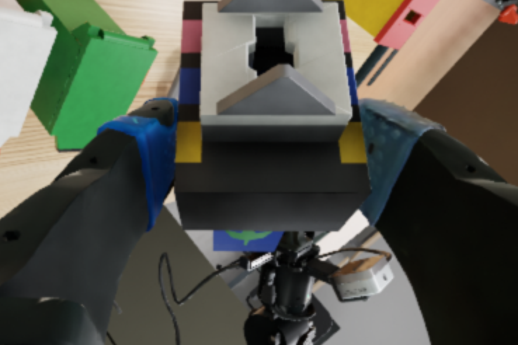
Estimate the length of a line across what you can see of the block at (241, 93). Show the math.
Actual size: about 4.4 cm
Edge pixels: (178, 93), (357, 93)
Size in pixels = 357 - 178 = 179 px
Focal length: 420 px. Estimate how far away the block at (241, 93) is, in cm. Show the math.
Distance = focal length * actual size / size in pixels = 420 * 4.4 / 179 = 10.3 cm
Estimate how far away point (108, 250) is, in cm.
8.9
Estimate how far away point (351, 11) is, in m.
0.389
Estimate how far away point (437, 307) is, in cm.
8.9
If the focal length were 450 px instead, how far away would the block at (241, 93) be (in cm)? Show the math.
Distance = focal length * actual size / size in pixels = 450 * 4.4 / 179 = 11.1 cm
